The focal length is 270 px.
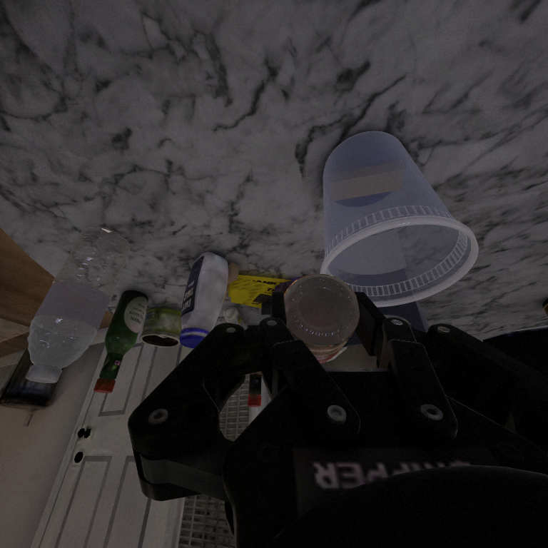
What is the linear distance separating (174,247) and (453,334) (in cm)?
37.5

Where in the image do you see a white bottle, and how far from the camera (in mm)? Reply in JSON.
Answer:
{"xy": [206, 271], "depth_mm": 380}

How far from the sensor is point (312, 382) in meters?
0.08

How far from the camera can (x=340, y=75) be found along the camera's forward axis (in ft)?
0.73

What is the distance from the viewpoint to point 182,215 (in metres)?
0.35

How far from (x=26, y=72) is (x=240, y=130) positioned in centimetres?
17.7

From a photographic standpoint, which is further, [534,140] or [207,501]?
[207,501]

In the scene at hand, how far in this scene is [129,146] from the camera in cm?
27.4

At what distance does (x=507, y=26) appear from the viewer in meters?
0.20

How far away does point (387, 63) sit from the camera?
0.708 feet

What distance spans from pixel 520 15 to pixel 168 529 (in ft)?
6.54

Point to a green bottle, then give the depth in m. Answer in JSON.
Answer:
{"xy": [115, 341], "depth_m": 0.451}

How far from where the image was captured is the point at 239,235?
382 millimetres

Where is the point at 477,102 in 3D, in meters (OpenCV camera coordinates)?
(0.181, -0.152, 0.239)

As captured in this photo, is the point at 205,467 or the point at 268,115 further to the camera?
the point at 268,115

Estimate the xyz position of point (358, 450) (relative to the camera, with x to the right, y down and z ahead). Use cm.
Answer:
(2.1, 4.4, 6.8)

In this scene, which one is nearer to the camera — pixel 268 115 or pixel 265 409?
pixel 265 409

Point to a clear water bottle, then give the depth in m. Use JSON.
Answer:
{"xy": [105, 250], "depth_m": 0.351}

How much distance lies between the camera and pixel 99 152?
28.0cm

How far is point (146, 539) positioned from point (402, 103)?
2.04m
